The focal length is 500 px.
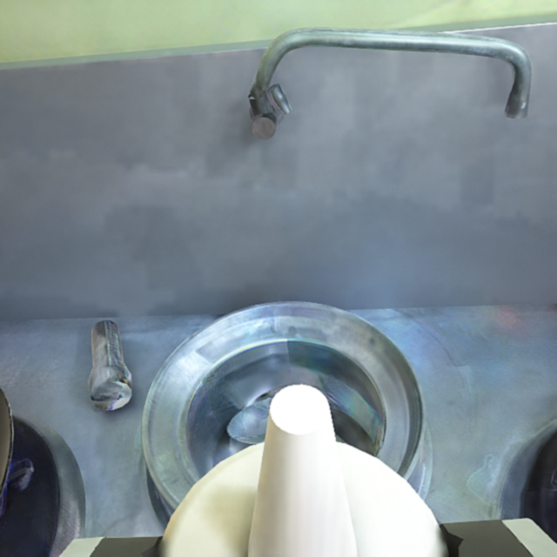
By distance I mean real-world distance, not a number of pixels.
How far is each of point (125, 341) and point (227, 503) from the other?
71.0cm

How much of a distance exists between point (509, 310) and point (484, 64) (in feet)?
1.184

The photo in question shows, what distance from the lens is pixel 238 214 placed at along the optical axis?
66.0 centimetres

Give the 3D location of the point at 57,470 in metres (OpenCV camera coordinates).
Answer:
(-0.252, 0.218, 0.565)

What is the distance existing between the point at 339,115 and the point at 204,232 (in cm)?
24.1

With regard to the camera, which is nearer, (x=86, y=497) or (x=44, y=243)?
(x=86, y=497)

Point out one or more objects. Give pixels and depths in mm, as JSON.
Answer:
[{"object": "silver cylinder", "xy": [111, 387], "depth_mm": 629}, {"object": "metal tap", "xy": [266, 118], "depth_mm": 531}]

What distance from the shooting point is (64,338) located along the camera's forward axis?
0.770m

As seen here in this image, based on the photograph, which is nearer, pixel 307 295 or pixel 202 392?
pixel 202 392

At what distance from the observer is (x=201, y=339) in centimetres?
63.6

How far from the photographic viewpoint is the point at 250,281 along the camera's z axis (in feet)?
2.408

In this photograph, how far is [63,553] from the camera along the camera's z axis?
0.077m

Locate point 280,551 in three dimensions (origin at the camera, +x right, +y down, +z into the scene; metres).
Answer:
(0.000, 0.033, 0.059)

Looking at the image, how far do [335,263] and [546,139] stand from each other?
29.8 cm

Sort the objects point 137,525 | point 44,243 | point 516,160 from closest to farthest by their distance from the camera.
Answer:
1. point 137,525
2. point 516,160
3. point 44,243

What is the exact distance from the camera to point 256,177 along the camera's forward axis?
0.624 metres

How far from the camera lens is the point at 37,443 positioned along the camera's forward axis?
58.5cm

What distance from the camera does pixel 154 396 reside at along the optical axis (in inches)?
22.47
